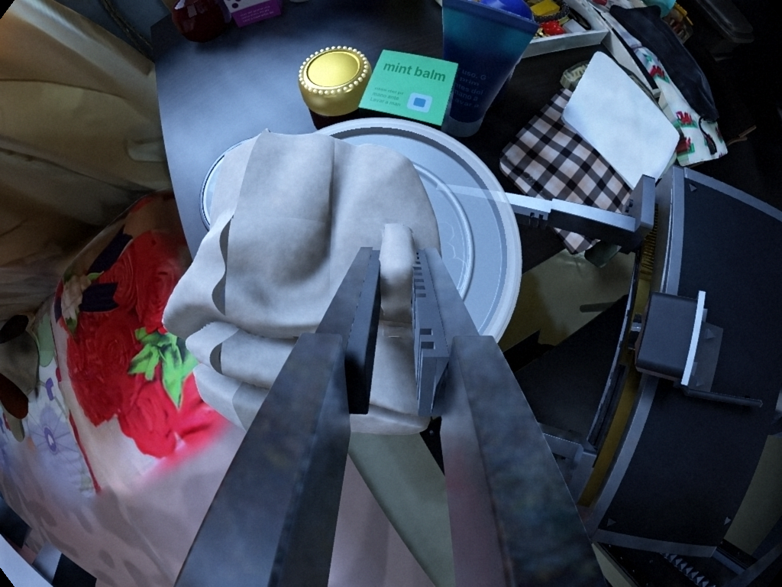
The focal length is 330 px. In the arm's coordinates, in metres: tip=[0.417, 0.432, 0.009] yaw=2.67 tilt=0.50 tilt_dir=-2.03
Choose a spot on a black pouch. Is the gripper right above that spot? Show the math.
Black pouch: at (682, 61)
Where the gripper would land: (398, 276)
Offset right in the image ≈ 0.308 m
Offset up in the image ≈ 0.257 m
Image right, in the arm's axes = (cos(yaw), sin(yaw)) = (cos(2.67), sin(2.67)) = (-0.891, 0.454)
Image up, in the arm's axes = (-sin(yaw), cos(yaw)) = (-0.454, -0.891)
Move = offset right · image right + offset up · image up = 0.308 · (-0.891, 0.454) + 0.257 · (-0.454, -0.891) = (-0.391, -0.089) m
Goal = tip + move = (0.417, 0.432) + (-0.391, -0.089) = (0.026, 0.343) m
Length of the move = √((-0.391)² + (-0.089)²) = 0.401 m
Lined up (within 0.02 m)? 0.401 ≥ 0.02, so no
